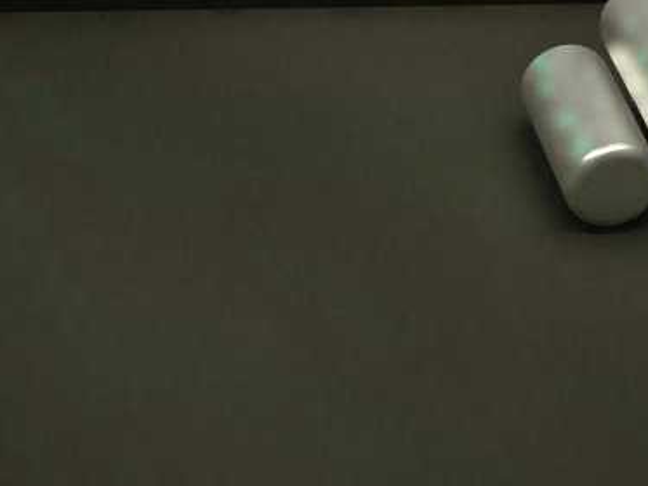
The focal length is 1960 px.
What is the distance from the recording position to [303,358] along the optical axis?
0.948 feet

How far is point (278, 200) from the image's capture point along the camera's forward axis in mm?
322

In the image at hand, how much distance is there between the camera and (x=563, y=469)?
10.71 inches

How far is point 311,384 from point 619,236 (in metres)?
0.064

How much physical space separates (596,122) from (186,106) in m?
0.074

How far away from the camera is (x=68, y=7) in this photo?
1.208 feet

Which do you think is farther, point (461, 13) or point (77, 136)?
point (461, 13)

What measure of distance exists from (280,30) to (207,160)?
4.7 cm

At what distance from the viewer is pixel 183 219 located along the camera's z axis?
1.037 feet

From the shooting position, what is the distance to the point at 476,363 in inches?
11.42

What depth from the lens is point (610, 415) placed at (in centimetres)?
28.2

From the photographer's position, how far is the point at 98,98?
34.5 cm

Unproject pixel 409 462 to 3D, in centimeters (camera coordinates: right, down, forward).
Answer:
(1.2, 3.0, 27.2)

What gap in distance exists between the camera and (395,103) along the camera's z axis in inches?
13.72

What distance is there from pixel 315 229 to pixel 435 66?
5.8 centimetres

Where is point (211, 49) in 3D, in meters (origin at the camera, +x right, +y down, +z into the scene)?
(-0.021, -0.036, 0.360)

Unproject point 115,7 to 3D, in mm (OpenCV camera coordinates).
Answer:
(-39, -44, 370)

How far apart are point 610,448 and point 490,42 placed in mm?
114

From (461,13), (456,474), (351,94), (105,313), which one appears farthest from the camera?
(461,13)

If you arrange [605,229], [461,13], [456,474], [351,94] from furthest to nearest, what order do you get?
[461,13]
[351,94]
[605,229]
[456,474]

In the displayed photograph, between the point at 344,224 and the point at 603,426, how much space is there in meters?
0.060

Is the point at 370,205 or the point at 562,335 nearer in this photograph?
the point at 562,335

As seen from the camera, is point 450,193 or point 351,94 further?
point 351,94
